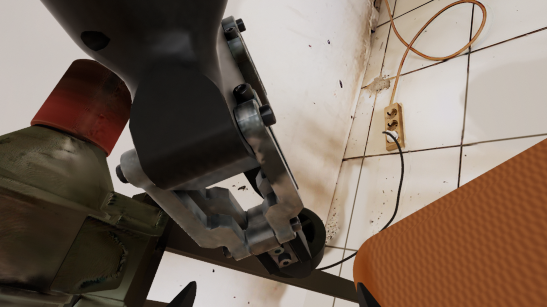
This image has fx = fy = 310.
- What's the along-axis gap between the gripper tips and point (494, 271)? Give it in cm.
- The approach-axis offset between the TCP and point (494, 271) is 9 centimeters.
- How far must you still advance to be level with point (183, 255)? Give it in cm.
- The fingertips would draw even with point (183, 255) after a forward move of 25 centimeters.
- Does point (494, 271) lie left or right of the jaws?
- Compared with the jaws, point (494, 271) is off to the right.
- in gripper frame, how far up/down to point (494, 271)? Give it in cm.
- For the arm to point straight at point (494, 271), its up/down shift in the gripper's frame is 7 centimeters down.
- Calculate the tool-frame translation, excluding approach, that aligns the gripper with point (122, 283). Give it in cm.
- The sideways and vertical offset from the gripper's axis to point (122, 283) is 16 centimeters left and 12 centimeters down.
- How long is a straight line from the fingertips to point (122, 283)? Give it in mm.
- From the fingertips, the distance to point (122, 283) comes to 237 millimeters.
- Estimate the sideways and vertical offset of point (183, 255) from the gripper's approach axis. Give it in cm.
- To line the gripper up with point (183, 255) in its own frame, it should move 15 centimeters left and 18 centimeters down.
